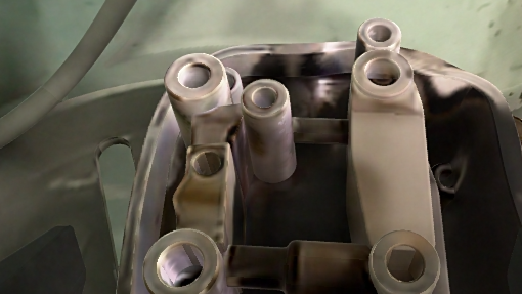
Check whether the spot at (161, 255) lies right of the TCP. Answer yes or no.
no
Sideways distance, fingertips to the spot at (286, 159)?
left: 0.006m
Going 0.074m along the direction the fingers point: short of the spot at (190, 96) still? Answer yes or no.
no
The spot at (286, 159) — how far ahead of the fingertips along the approach axis?
0.050m
